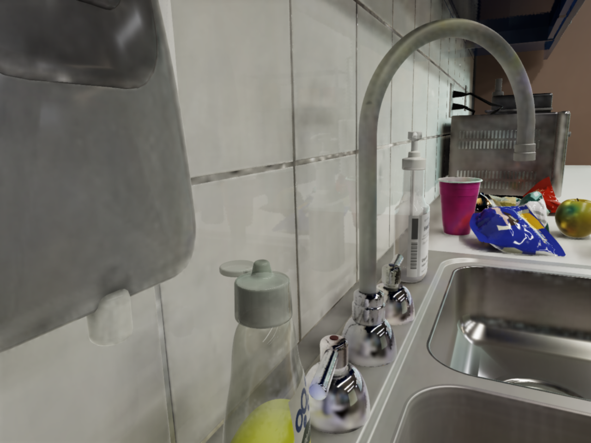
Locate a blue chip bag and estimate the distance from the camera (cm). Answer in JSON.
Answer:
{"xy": [528, 237], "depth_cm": 77.3}

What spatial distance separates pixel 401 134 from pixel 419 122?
0.21 meters

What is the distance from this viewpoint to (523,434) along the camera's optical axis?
14.81 inches

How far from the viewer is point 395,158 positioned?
2.722 feet

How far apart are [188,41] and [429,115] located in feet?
3.27

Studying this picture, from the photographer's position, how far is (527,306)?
70.5 cm

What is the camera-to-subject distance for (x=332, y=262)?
1.807 feet

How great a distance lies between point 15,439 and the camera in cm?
19.5

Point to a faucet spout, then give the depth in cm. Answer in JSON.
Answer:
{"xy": [406, 43], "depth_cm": 38.7}

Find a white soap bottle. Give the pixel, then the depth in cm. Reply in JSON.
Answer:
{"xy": [408, 224], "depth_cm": 61.7}

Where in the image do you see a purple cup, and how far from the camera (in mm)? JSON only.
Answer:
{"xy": [457, 216], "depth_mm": 903}

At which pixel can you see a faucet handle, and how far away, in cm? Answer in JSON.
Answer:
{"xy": [320, 386], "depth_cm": 28.6}

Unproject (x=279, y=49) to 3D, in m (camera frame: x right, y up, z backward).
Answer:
(-0.015, 0.159, -0.388)

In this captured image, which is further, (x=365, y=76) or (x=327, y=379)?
(x=365, y=76)

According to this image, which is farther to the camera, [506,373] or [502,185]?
[502,185]

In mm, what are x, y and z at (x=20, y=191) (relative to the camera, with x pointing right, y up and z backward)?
(-49, 5, -75)

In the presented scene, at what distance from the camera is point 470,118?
1.32 m

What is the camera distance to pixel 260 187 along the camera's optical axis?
0.38 meters

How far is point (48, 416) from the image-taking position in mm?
209

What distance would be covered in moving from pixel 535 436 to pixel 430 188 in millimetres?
949

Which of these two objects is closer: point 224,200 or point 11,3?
point 11,3

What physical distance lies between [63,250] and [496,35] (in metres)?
0.46
